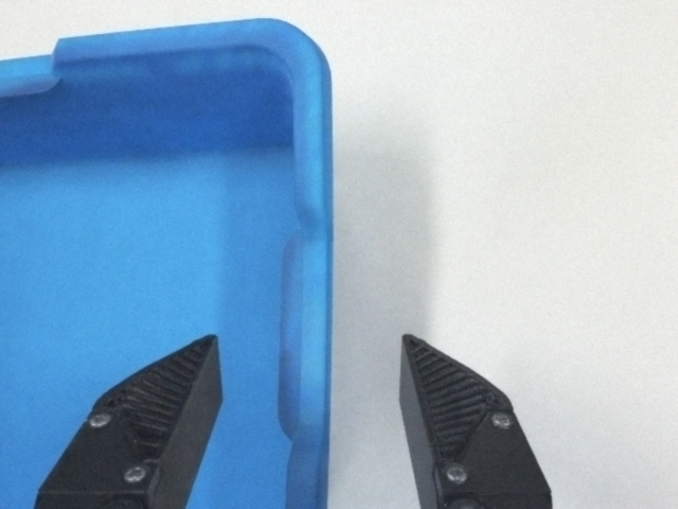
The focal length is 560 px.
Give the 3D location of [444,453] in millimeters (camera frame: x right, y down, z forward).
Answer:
(25, 48, 135)

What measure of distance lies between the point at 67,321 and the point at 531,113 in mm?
261

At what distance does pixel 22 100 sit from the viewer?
0.260 meters

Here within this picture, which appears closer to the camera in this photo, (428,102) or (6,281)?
(428,102)

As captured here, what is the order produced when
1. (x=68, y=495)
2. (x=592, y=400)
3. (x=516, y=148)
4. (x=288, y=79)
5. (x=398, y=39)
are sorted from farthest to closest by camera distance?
1. (x=398, y=39)
2. (x=516, y=148)
3. (x=592, y=400)
4. (x=288, y=79)
5. (x=68, y=495)

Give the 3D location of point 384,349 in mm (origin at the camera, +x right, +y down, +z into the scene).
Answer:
(21, 45, 263)

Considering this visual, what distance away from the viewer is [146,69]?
0.760 feet

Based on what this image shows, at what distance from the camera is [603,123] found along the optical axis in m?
0.255

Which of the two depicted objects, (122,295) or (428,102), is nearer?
(428,102)

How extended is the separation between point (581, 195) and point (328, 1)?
163 mm

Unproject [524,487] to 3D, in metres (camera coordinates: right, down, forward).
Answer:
(0.040, 0.050, 0.121)

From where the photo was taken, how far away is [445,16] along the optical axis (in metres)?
0.279

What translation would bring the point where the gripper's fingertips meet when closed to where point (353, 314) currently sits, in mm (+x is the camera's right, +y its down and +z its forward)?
(17, -7, 73)

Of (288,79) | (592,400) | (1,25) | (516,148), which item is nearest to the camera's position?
(288,79)

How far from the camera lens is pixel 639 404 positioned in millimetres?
236

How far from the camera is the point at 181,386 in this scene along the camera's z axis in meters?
0.159

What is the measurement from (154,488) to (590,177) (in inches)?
8.63

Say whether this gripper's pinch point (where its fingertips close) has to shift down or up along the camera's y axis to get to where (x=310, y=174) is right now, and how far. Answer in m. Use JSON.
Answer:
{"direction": "up", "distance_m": 0.064}

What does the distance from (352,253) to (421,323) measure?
4.7 centimetres

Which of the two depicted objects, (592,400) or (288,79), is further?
(592,400)

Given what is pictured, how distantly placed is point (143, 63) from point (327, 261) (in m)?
0.113

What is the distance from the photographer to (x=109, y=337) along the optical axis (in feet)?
0.964

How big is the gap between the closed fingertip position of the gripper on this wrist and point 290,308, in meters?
0.020

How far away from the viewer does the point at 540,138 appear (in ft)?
0.854

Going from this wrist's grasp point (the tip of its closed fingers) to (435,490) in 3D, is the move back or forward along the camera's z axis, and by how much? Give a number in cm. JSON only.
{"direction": "back", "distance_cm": 7.1}

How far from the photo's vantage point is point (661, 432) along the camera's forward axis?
9.15 inches

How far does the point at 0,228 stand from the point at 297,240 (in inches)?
8.28
